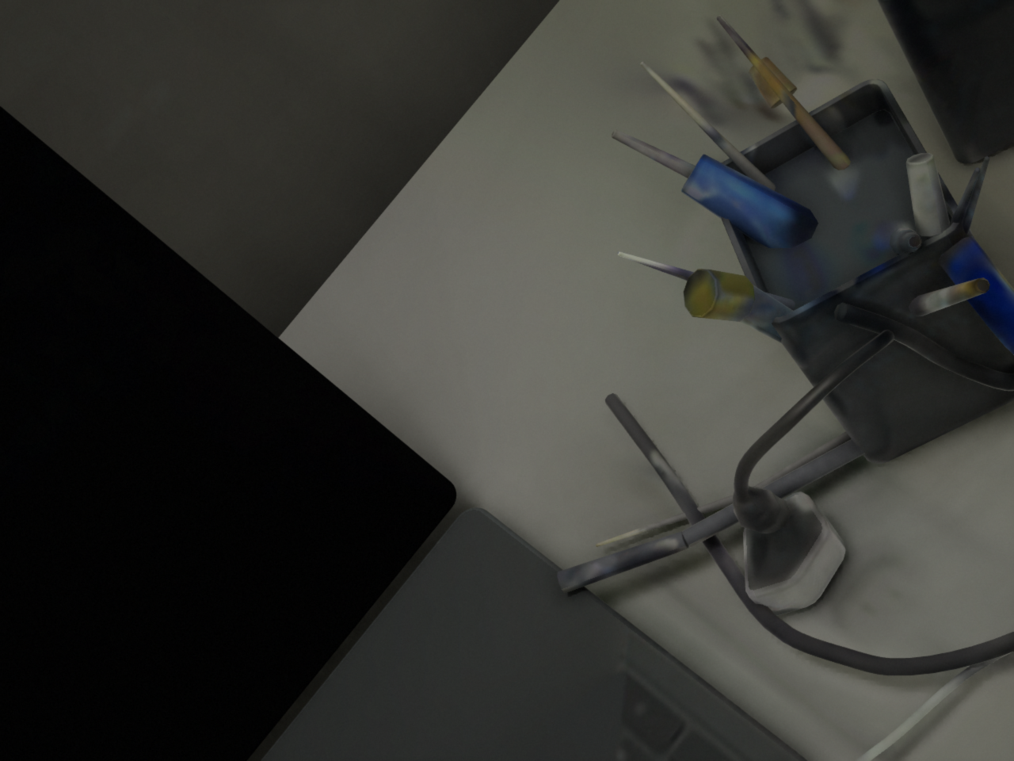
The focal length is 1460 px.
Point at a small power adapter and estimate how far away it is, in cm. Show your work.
Position in the image: (794, 563)
Endpoints: (745, 590), (832, 526)
Size in pixels = sqrt((832 - 745)^2 + (590 - 526)^2) = 108 px
True size: about 3.8 cm
Distance from the camera = focal length * true size / size in pixels = 1460 * 3.8 / 108 = 51.4 cm
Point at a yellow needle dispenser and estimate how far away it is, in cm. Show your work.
Position in the image: (709, 285)
Endpoints: (732, 320), (745, 275)
Size in pixels = sqrt((745 - 732)^2 + (320 - 275)^2) = 47 px
True size: about 1.5 cm
Distance from the camera = focal length * true size / size in pixels = 1460 * 1.5 / 47 = 46.6 cm
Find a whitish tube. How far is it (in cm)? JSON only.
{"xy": [929, 204], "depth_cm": 44.6}
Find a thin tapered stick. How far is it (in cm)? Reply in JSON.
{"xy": [705, 125], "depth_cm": 50.6}
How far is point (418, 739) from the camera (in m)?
0.56
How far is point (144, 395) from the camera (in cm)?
54.9
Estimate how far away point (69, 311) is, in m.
0.53
